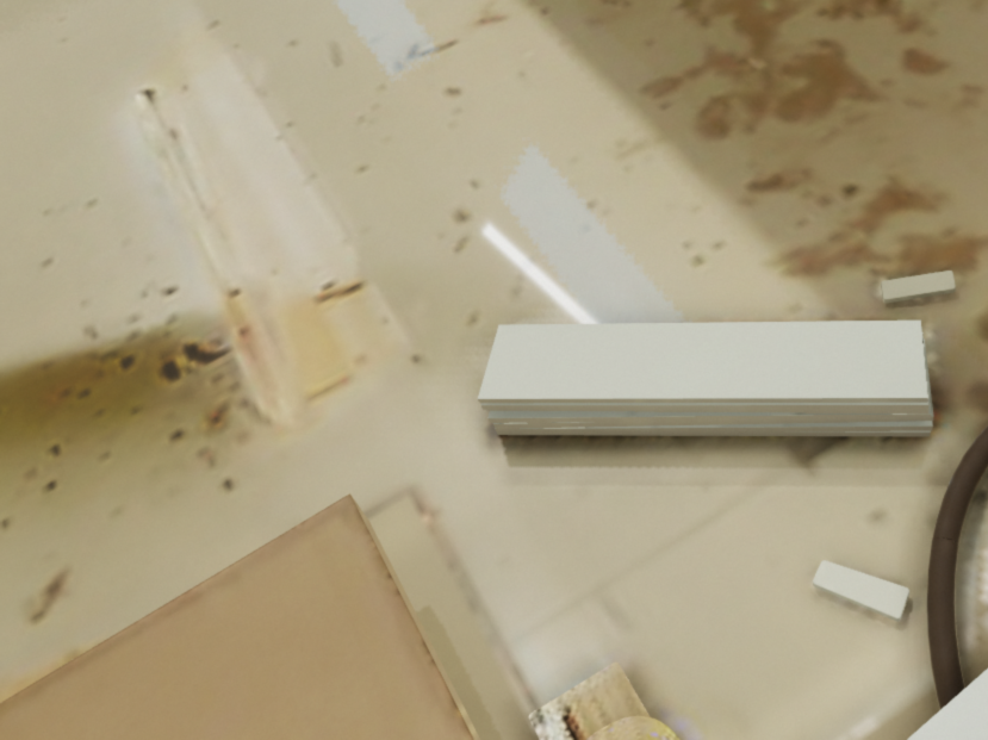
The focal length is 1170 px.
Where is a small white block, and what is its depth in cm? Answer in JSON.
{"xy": [861, 586], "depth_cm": 31.4}
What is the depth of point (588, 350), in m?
0.356
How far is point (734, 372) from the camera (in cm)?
34.2
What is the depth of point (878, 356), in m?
0.338
